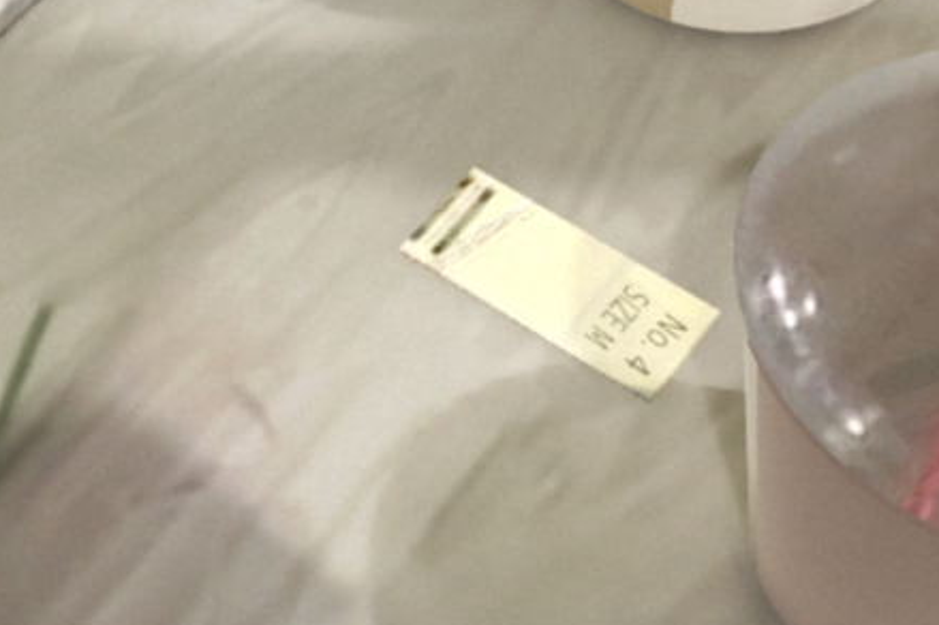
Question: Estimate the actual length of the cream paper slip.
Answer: approximately 92 mm

